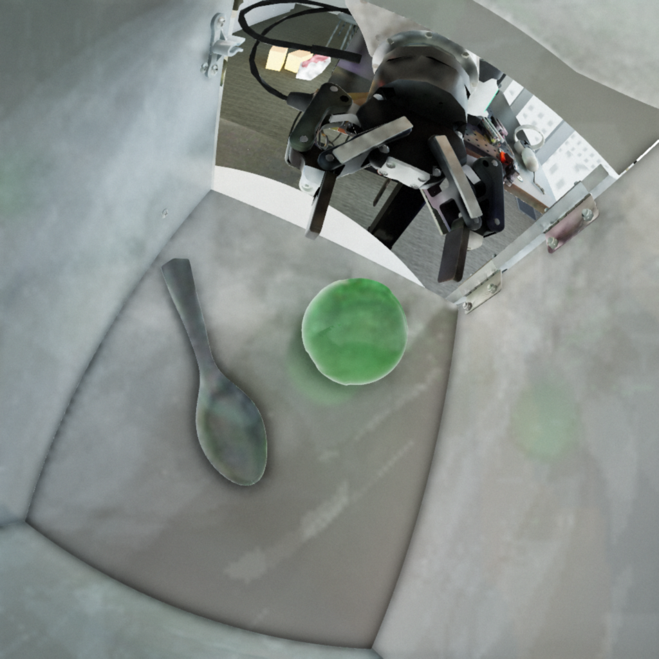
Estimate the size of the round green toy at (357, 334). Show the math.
Physical size ≈ 6.2 cm
Edge pixels: (327, 286), (384, 376)
Size in pixels = √((384 - 327)² + (376 - 286)²) = 107 px
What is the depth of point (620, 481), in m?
0.079
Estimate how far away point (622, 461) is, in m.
0.082
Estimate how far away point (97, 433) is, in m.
0.154
